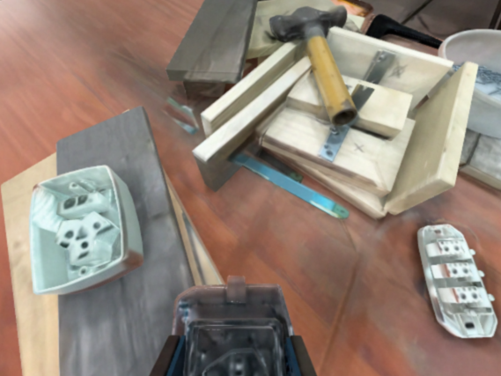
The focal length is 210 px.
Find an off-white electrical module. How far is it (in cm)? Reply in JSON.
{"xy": [449, 252], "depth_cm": 20.0}
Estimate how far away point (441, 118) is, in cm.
22.1
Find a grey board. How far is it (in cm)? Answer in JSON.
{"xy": [225, 39], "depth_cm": 29.3}
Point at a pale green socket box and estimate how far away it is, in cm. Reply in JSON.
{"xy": [76, 241], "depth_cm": 14.3}
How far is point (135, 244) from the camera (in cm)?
15.5
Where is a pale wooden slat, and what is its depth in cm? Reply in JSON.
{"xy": [255, 115], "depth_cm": 23.2}
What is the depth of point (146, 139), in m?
0.22
